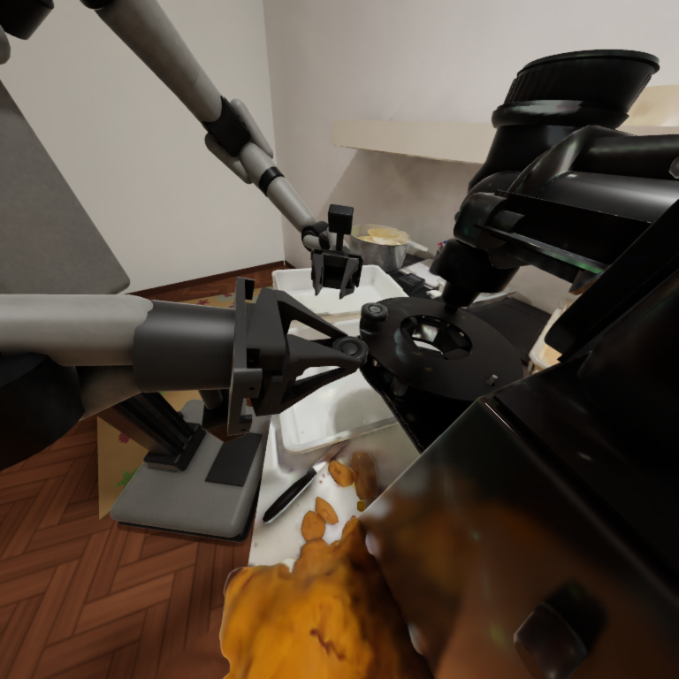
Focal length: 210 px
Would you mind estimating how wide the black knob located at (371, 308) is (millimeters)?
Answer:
About 34 mm
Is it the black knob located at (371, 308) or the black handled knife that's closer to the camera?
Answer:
The black knob
